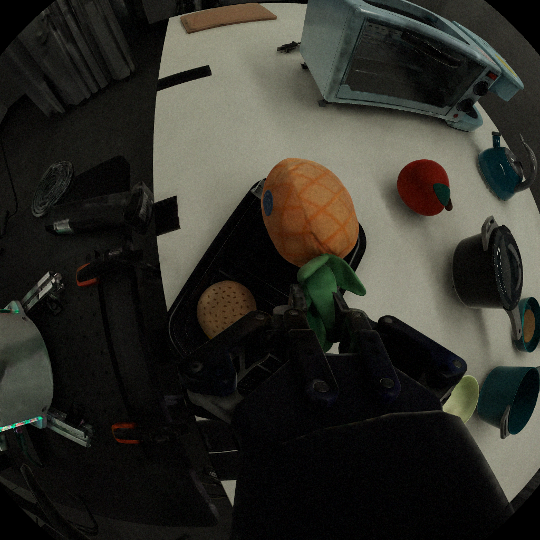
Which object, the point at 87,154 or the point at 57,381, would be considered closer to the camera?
the point at 57,381

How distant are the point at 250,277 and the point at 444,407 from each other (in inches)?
13.49

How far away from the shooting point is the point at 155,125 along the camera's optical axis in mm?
319

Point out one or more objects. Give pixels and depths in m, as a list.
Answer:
- blue kettle (507, 187): 0.290 m
- wooden cutting board (230, 17): 0.407 m
- black saucepan (477, 287): 0.224 m
- pan lid (508, 269): 0.192 m
- pineapple plush toy (302, 222): 0.160 m
- teal pot (501, 388): 0.208 m

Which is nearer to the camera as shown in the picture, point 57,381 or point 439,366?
point 439,366

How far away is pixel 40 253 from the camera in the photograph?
0.265m

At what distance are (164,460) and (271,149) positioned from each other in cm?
45.7

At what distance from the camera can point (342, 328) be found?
0.135 m

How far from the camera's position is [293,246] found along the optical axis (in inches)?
6.96

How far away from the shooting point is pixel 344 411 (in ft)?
0.224

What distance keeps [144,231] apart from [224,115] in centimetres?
22.5

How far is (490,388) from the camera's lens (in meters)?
0.230

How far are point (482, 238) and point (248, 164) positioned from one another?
0.329m

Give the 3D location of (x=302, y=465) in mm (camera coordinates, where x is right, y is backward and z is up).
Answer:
(7, -36, -39)

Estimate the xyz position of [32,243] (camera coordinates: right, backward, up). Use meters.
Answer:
(-0.418, -0.267, 0.046)

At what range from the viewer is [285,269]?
27.8 cm

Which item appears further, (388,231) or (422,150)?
(422,150)

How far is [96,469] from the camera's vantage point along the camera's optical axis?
0.204m
